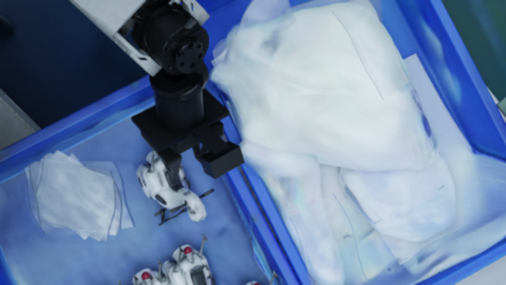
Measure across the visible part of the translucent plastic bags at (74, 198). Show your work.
Real span ≈ 9.0 cm
Opposite edges: (64, 226), (87, 168)
Span in pixels = √((87 − 64)² + (226 − 168)²) = 62 px
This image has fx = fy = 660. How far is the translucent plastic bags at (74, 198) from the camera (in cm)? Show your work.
Distance from the camera = focal length × real span ÷ span in pixels = 660 × 9.0 ÷ 62 = 95.8 cm
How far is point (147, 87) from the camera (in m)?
0.942
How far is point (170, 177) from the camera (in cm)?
94.7
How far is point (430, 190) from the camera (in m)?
0.984
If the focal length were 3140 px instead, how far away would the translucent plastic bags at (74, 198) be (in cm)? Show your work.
Distance from the camera = focal length × real span ÷ span in pixels = 3140 × 9.0 ÷ 62 = 455.8 cm
